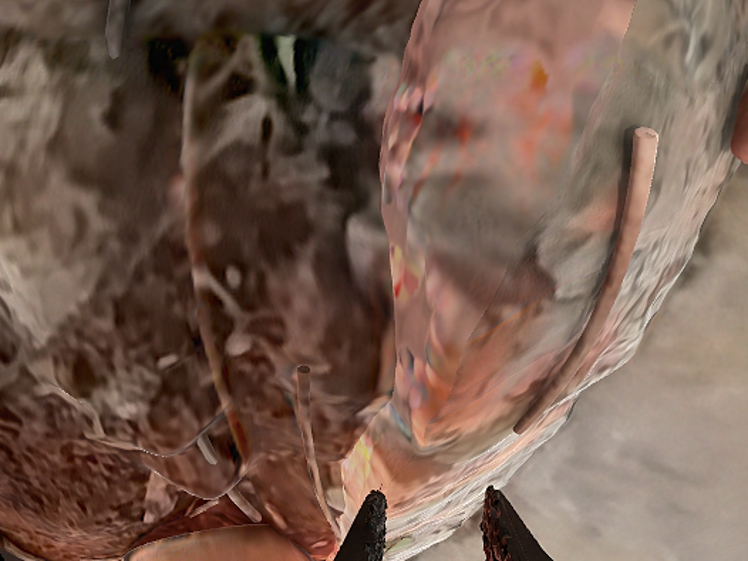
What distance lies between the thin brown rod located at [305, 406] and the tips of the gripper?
About 77mm straight-line.
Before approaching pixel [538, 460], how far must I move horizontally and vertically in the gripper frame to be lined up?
In the gripper frame, pointing the fingers straight at pixel [538, 460] calls for a shift of 104mm to the right and 156mm down.
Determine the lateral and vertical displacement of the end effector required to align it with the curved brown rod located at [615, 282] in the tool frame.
Move the gripper 60mm to the right and 61mm up.
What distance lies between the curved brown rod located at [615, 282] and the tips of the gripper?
About 92mm straight-line.
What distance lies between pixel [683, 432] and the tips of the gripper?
About 188mm straight-line.
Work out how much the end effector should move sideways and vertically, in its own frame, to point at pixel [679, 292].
In the gripper frame, pointing the fingers straight at pixel [679, 292] calls for a shift of 160mm to the right and 22mm up.
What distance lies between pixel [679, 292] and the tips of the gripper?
About 188mm straight-line.
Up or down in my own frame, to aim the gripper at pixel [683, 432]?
For pointing at pixel [683, 432], the required vertical shift in the gripper's own frame is down.
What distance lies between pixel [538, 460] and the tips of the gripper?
About 223mm straight-line.
